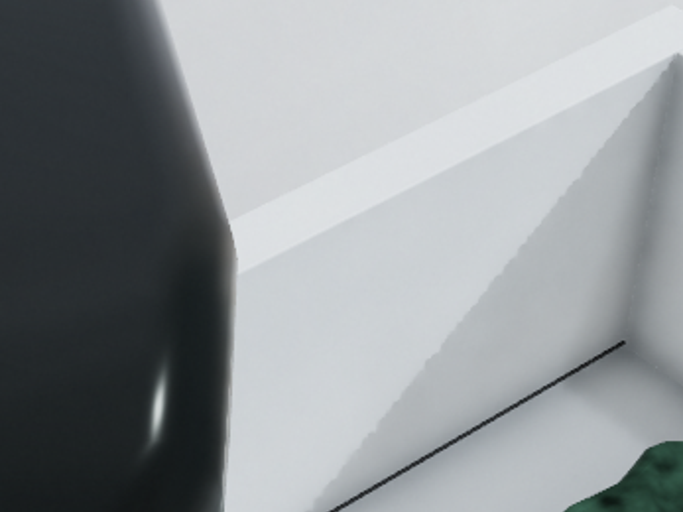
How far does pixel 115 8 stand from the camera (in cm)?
15.5

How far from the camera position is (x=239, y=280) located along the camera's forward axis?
0.358 metres

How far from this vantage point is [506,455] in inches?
16.73

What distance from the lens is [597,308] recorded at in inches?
17.25

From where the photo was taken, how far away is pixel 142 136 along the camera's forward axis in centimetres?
14.4

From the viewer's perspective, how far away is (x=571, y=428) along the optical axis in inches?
17.00

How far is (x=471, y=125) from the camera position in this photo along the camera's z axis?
0.391 metres

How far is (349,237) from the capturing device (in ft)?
1.222

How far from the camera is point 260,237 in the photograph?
364 mm
